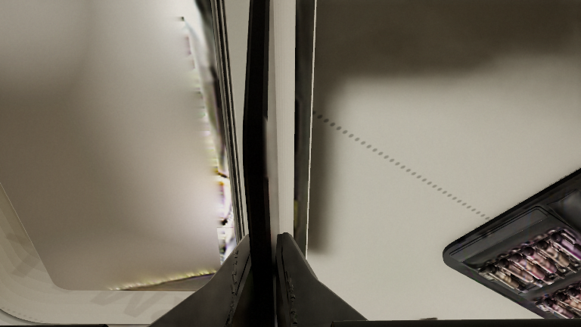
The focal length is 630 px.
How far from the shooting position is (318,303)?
0.318 ft

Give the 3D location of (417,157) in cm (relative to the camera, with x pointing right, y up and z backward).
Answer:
(4.5, 0.2, -22.4)

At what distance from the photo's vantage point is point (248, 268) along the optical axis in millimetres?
119

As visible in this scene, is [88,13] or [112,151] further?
[112,151]

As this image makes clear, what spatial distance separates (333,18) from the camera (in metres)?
0.181

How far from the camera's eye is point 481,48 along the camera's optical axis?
189 millimetres

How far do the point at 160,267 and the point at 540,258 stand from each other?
15.2 cm

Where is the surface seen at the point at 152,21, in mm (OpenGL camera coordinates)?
(-33, 34, -151)

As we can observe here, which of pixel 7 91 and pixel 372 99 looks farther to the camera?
pixel 372 99

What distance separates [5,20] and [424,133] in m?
0.132

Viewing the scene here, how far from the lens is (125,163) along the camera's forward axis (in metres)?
0.188

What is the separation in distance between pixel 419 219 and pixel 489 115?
0.059 metres

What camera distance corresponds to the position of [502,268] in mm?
267

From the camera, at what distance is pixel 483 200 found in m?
0.243

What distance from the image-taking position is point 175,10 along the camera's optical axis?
0.487ft

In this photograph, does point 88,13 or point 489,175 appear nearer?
point 88,13

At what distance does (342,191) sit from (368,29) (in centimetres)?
7.4
